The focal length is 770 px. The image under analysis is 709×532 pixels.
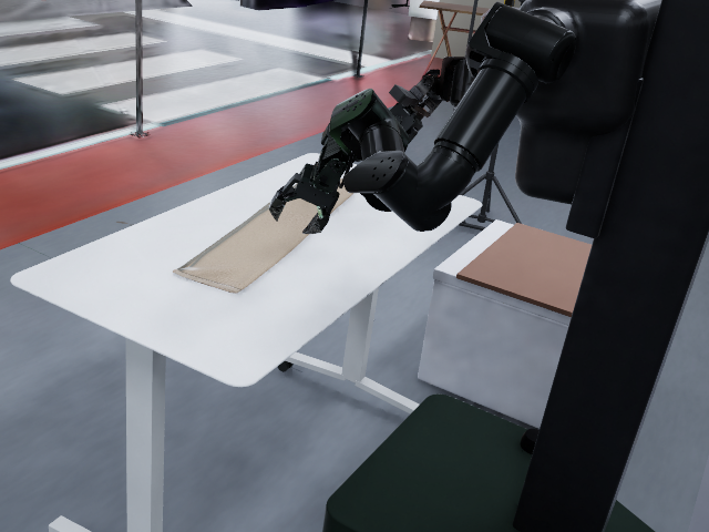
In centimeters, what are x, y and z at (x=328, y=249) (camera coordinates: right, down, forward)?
(-6.2, -3.8, 185.4)

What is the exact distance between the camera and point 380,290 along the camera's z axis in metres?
3.396

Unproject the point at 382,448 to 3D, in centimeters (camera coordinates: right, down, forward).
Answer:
(7.0, 45.4, 193.1)

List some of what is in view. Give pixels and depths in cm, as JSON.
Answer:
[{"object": "brown board", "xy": [542, 273], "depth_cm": 262.6}, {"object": "black tripod stand", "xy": [487, 190], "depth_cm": 393.1}]

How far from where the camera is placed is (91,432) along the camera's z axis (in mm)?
2350

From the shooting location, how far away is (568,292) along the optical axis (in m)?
2.518

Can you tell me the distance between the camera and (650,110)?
1.313 m

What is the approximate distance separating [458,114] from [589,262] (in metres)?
0.453

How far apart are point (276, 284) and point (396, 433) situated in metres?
0.577

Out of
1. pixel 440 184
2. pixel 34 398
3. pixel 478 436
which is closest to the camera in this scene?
pixel 440 184

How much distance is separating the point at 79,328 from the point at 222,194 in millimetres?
1110

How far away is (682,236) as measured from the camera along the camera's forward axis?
53.27 inches

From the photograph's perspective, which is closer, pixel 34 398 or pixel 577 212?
pixel 577 212

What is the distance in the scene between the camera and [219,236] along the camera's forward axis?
1.845 meters

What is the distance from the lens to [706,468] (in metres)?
2.535

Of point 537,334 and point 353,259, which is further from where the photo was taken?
point 537,334

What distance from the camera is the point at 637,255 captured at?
140.3 cm

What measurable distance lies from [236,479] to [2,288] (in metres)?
1.443
